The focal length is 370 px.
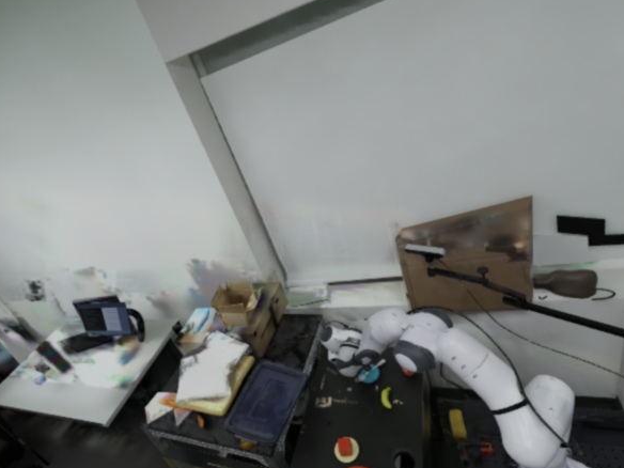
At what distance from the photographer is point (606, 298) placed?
5.581 feet

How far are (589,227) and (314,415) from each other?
146.5 centimetres

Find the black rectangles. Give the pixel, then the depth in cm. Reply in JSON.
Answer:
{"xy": [586, 228], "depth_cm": 173.7}

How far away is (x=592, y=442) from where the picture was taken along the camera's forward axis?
128.0 centimetres

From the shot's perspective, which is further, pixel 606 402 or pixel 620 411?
pixel 606 402

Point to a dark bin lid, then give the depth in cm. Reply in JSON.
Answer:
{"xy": [255, 422], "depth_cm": 153.2}

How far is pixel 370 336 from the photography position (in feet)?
4.120

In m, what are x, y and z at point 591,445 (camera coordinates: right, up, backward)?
(0.880, -0.673, -1.265)

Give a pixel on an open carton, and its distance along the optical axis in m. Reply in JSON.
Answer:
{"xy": [243, 309], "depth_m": 1.828}

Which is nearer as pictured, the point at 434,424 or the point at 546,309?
the point at 546,309

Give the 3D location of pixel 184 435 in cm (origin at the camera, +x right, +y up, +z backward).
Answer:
(-58.5, -91.5, -162.3)

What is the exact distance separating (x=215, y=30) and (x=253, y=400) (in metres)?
1.583

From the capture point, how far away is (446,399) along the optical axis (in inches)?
91.25

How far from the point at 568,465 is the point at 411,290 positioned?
0.915 m

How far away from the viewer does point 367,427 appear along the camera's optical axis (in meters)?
1.521

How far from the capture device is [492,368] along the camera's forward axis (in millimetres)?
1004

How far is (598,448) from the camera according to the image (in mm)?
1253

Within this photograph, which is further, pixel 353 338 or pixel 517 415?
pixel 353 338

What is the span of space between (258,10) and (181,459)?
6.522ft

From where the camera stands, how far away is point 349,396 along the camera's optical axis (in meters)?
1.658
